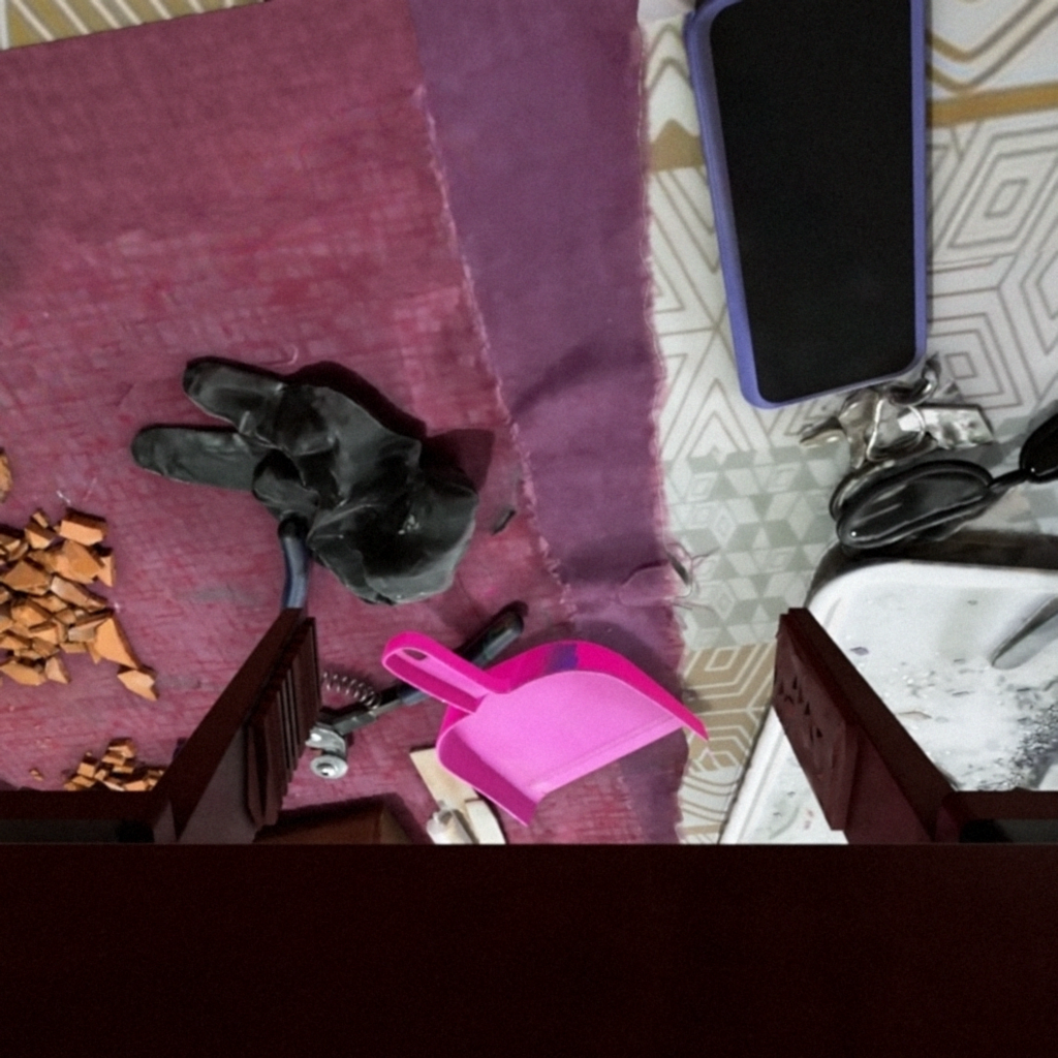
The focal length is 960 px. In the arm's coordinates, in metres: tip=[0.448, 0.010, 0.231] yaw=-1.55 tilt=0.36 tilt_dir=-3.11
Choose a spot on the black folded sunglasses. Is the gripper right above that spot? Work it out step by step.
Black folded sunglasses: at (864, 533)
Where the gripper would land: (535, 215)
Error right in the image ~ 0.157 m
Error up in the image ~ -0.150 m
Image right, in the arm's axes = (cos(yaw), sin(yaw)) = (cos(-1.55), sin(-1.55)) = (0.021, -1.000)
Image up, in the arm's axes = (-sin(yaw), cos(yaw)) = (1.000, 0.021)
Move = error right * image right + error up * image up = 0.157 * (0.021, -1.000) + (-0.150) * (1.000, 0.021) = (-0.147, -0.160) m
New position = tip + move = (0.448, 0.010) + (-0.147, -0.160) = (0.301, -0.150) m
Distance to move = sqrt((-0.147)**2 + (-0.160)**2) = 0.217 m
Lined up (within 0.02 m)? 0.217 >= 0.02, so no
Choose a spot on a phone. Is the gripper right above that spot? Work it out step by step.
Phone: at (796, 154)
Where the gripper would land: (535, 215)
Error right in the image ~ 0.095 m
Error up in the image ~ 0.026 m
Image right, in the arm's axes = (cos(yaw), sin(yaw)) = (cos(-1.55), sin(-1.55)) = (0.021, -1.000)
Image up, in the arm's axes = (-sin(yaw), cos(yaw)) = (1.000, 0.021)
Move = error right * image right + error up * image up = 0.095 * (0.021, -1.000) + 0.026 * (1.000, 0.021) = (0.028, -0.094) m
New position = tip + move = (0.448, 0.010) + (0.028, -0.094) = (0.476, -0.084) m
Distance to move = sqrt(0.028**2 + (-0.094)**2) = 0.098 m
Lined up (within 0.02 m)? 0.098 >= 0.02, so no
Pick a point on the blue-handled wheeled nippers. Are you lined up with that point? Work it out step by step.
Blue-handled wheeled nippers: at (333, 754)
Where the gripper would land: (535, 215)
Error right in the image ~ -0.119 m
Error up in the image ~ -0.321 m
Image right, in the arm's axes = (cos(yaw), sin(yaw)) = (cos(-1.55), sin(-1.55)) = (0.021, -1.000)
Image up, in the arm's axes = (-sin(yaw), cos(yaw)) = (1.000, 0.021)
Move = error right * image right + error up * image up = -0.119 * (0.021, -1.000) + (-0.321) * (1.000, 0.021) = (-0.323, 0.112) m
New position = tip + move = (0.448, 0.010) + (-0.323, 0.112) = (0.125, 0.122) m
Distance to move = sqrt((-0.323)**2 + 0.112**2) = 0.342 m
Lined up (within 0.02 m)? 0.342 >= 0.02, so no
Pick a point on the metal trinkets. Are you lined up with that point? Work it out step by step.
Metal trinkets: at (854, 414)
Where the gripper would land: (535, 215)
Error right in the image ~ 0.143 m
Error up in the image ~ -0.091 m
Image right, in the arm's axes = (cos(yaw), sin(yaw)) = (cos(-1.55), sin(-1.55)) = (0.021, -1.000)
Image up, in the arm's axes = (-sin(yaw), cos(yaw)) = (1.000, 0.021)
Move = error right * image right + error up * image up = 0.143 * (0.021, -1.000) + (-0.091) * (1.000, 0.021) = (-0.088, -0.145) m
New position = tip + move = (0.448, 0.010) + (-0.088, -0.145) = (0.360, -0.135) m
Distance to move = sqrt((-0.088)**2 + (-0.145)**2) = 0.170 m
Lined up (within 0.02 m)? 0.170 >= 0.02, so no
